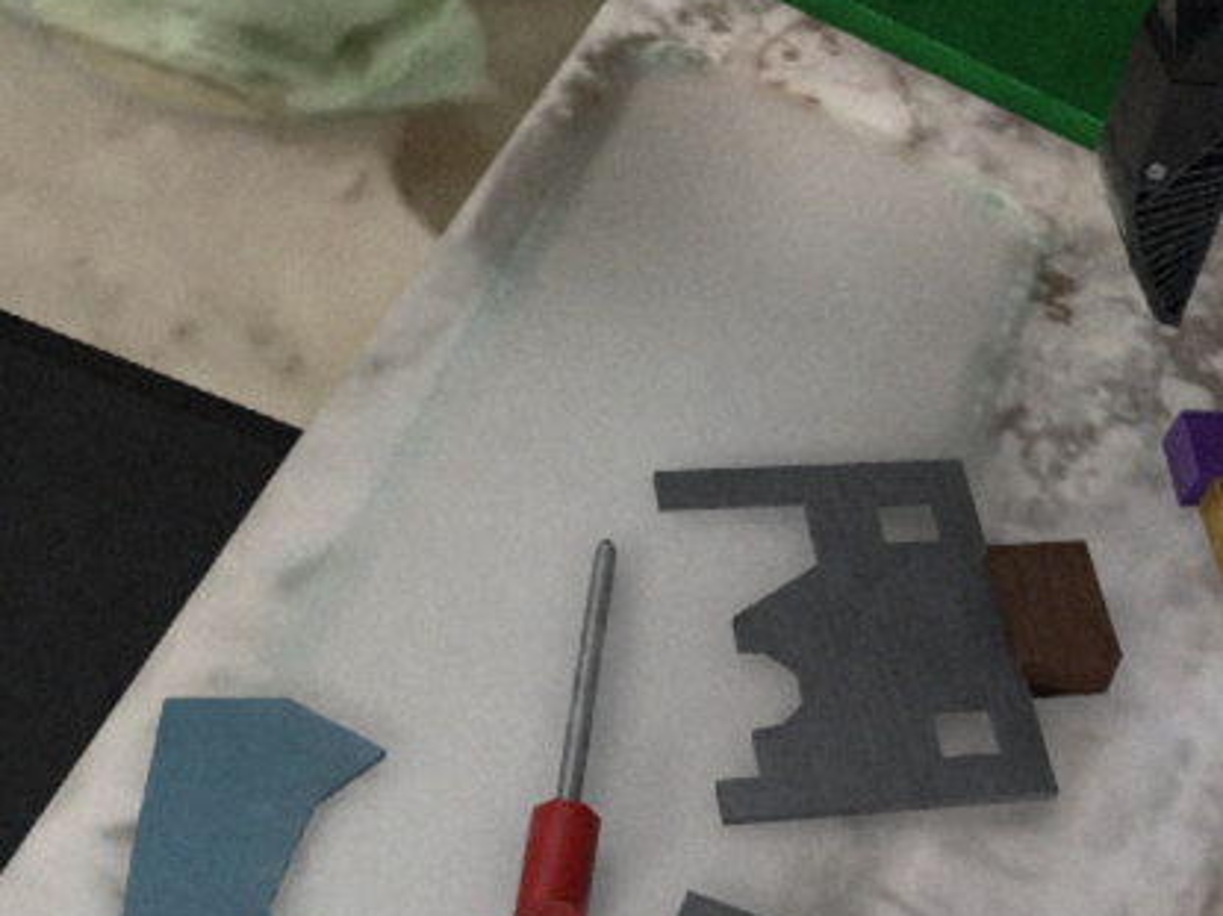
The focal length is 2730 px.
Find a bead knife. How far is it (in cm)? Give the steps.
Location: (917, 658)
Edge pixels: (737, 645), (1110, 615)
Size in pixels = √((1110 - 737)² + (645 - 615)²) = 374 px
True size ≈ 8.6 cm
Distance = focal length × true size / size in pixels = 2730 × 8.6 / 374 = 62.8 cm
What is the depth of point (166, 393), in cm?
131.3
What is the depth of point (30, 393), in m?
1.28
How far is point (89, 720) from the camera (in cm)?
117.8
